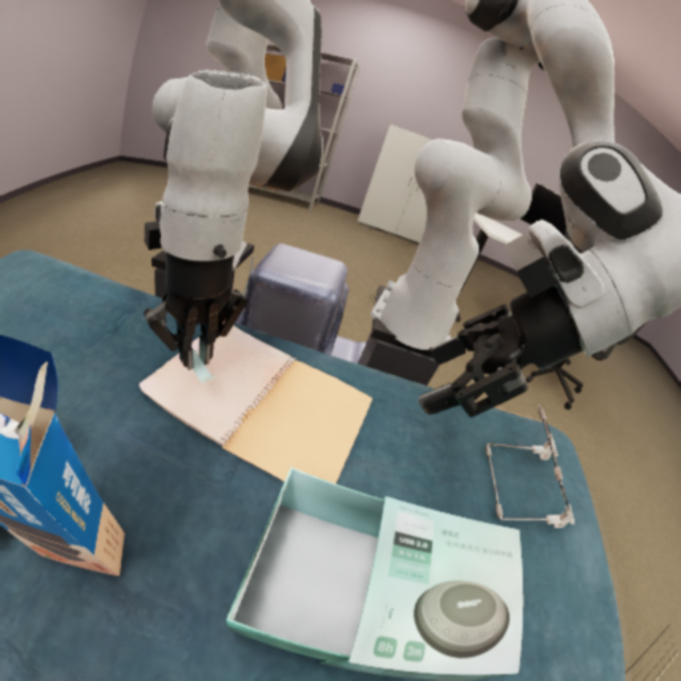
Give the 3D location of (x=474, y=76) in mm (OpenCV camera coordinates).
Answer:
(230, -455, 428)

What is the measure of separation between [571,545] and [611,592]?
127mm

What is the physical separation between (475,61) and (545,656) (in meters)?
0.908

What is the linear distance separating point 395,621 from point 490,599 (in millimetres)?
97

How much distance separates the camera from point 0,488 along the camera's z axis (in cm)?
10.7

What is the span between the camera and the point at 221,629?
22.4cm

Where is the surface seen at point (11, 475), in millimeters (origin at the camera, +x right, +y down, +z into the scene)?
(-167, 69, 104)

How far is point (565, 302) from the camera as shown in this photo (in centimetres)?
23.6

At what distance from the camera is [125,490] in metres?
0.302

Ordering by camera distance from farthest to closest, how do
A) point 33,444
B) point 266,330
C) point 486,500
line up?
point 266,330 → point 486,500 → point 33,444

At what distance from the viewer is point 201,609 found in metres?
0.234

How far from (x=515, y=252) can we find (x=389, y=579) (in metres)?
0.300

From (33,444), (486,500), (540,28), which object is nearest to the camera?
(33,444)

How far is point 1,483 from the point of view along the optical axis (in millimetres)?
103

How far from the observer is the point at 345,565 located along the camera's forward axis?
1.021 feet

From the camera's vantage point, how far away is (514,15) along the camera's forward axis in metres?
0.288

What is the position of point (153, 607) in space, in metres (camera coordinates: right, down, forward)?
(-0.178, 0.255, 0.218)

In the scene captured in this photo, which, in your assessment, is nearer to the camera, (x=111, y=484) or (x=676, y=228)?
(x=676, y=228)

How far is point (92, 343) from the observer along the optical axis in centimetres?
44.0

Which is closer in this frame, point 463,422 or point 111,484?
point 111,484

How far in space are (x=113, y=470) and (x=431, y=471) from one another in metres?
0.420

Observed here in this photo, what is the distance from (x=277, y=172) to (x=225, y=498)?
37.1 centimetres

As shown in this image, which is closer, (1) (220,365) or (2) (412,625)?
(2) (412,625)
